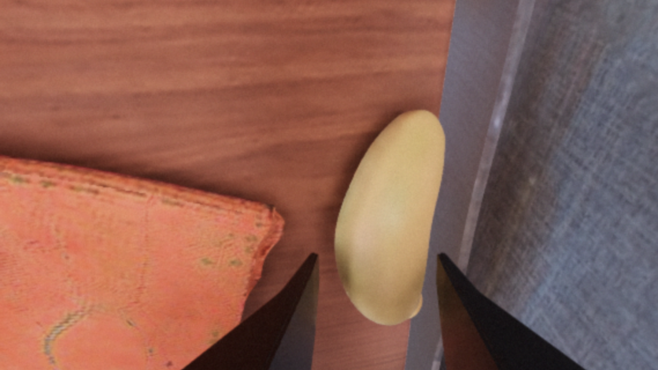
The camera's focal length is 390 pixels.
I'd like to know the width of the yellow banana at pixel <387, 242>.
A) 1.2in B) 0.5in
A) 1.2in
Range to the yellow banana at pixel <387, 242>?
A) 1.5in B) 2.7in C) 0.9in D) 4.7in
D) 4.7in
